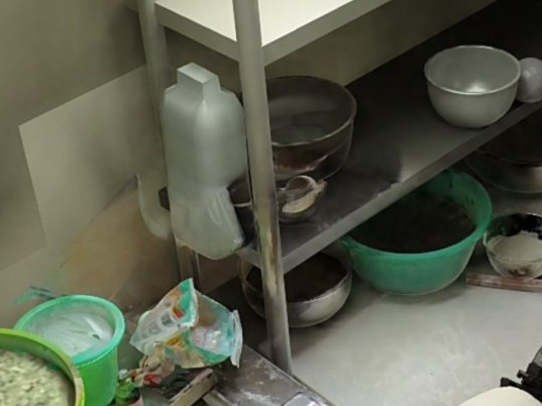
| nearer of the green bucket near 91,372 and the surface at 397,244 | green bucket near 91,372 |
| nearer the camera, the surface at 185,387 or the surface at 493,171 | surface at 185,387 |
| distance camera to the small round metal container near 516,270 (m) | 2.65 |
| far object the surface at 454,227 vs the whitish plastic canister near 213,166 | surface at 454,227 |
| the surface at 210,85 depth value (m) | 2.13 |
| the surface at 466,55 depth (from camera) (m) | 2.70 |
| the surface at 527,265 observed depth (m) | 2.63 |
